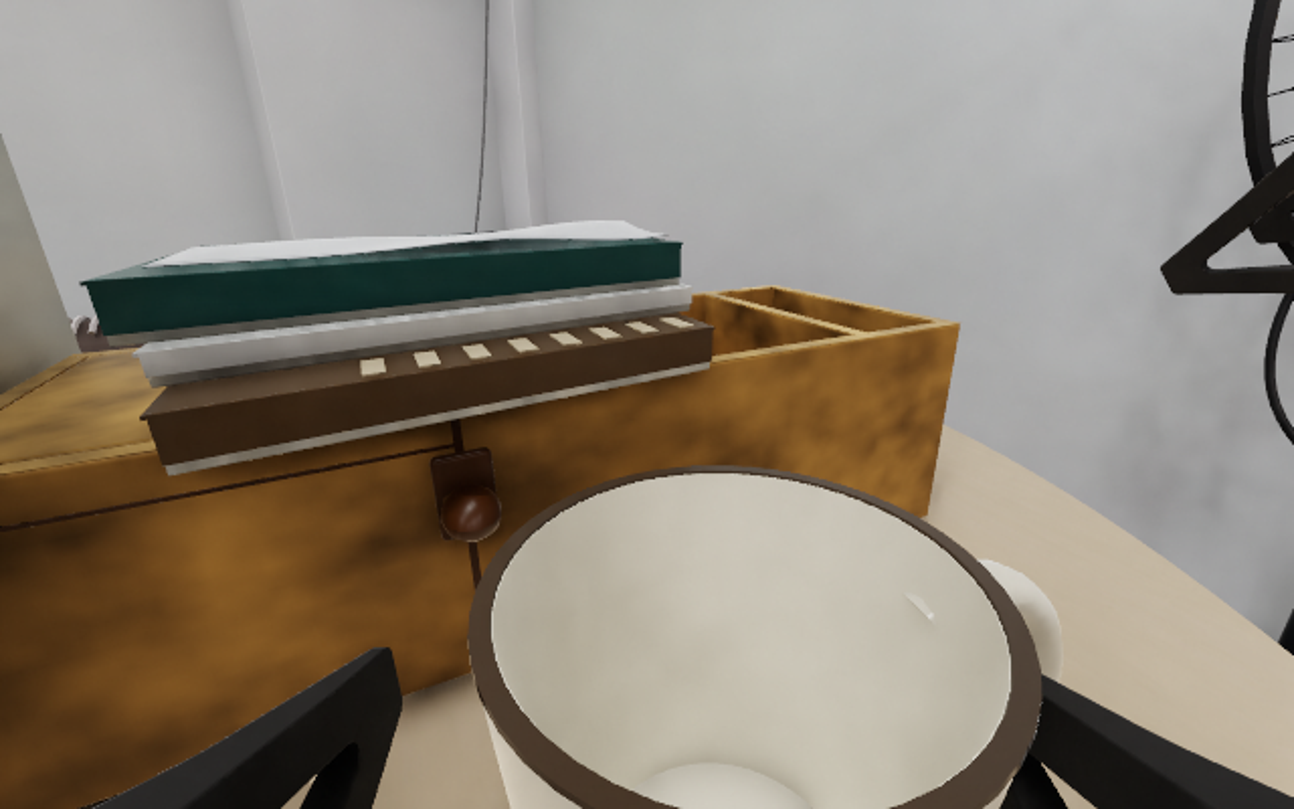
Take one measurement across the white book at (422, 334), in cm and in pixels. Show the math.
Real size: about 13.9 cm
Edges: (141, 366), (689, 305)
Size in pixels = sqrt((689 - 141)^2 + (366 - 305)^2) = 551 px
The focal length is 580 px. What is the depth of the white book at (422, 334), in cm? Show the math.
Depth = focal length * real size / size in pixels = 580 * 13.9 / 551 = 14.6 cm
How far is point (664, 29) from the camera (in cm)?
132.9
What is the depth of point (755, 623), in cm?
12.9
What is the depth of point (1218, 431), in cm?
91.3
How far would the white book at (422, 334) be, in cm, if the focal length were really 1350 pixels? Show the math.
Depth = focal length * real size / size in pixels = 1350 * 13.9 / 551 = 34.1 cm
